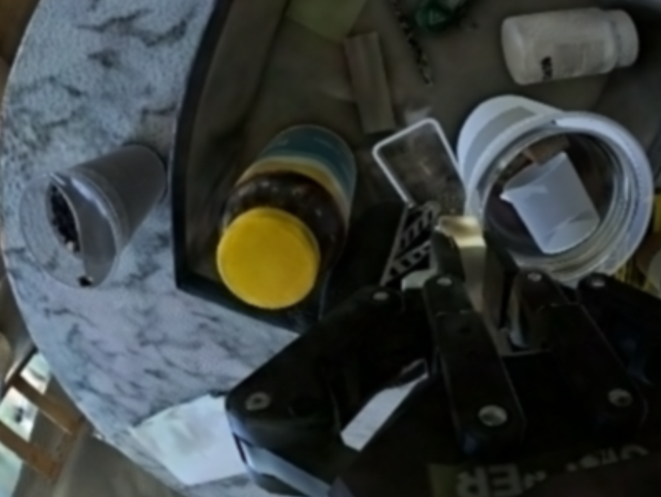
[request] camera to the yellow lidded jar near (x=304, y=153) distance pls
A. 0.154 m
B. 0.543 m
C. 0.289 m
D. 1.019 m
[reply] C
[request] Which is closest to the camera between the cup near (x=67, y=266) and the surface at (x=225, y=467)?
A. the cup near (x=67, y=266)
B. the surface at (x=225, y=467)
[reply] A
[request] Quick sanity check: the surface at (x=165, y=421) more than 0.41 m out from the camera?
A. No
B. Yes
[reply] B
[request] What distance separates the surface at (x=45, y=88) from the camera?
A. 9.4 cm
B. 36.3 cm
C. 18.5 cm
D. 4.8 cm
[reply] B
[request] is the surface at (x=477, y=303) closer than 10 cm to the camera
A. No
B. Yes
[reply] A
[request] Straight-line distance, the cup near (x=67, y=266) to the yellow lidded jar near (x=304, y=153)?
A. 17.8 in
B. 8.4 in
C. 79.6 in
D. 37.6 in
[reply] B
